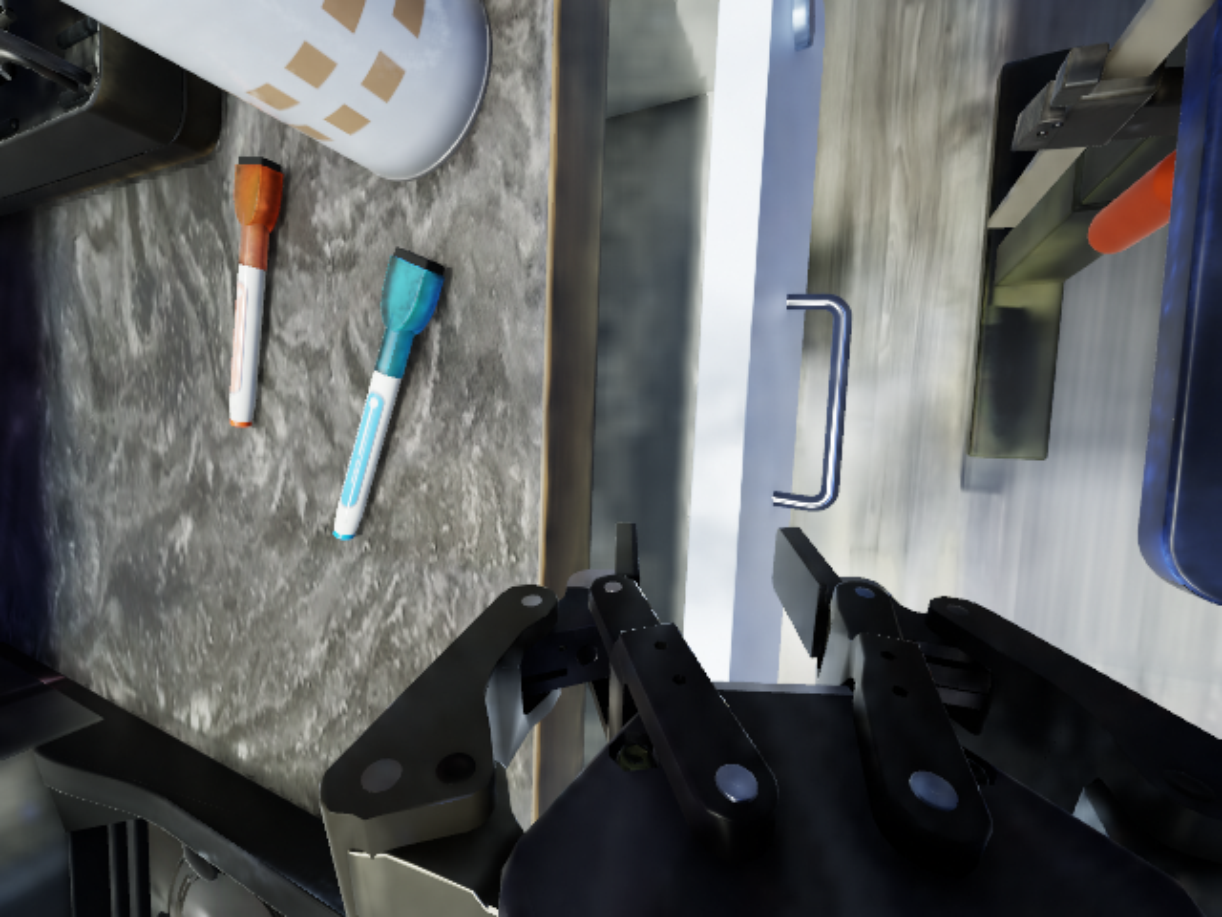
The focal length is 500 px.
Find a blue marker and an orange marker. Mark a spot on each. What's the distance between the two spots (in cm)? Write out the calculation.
Blue marker: at (398, 341), depth ≈ 18.6 cm
Orange marker: at (237, 404), depth ≈ 23.3 cm
Difference across the image ≈ 9.7 cm
Depth difference = 23.3 - 18.6 = 4.7 cm
Distance = √(difference across the image² + depth difference²) = √(9.7² + 4.7²) = 10.8 cm
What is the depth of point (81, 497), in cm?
32.7
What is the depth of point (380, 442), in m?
0.200
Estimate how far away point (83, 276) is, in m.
0.311
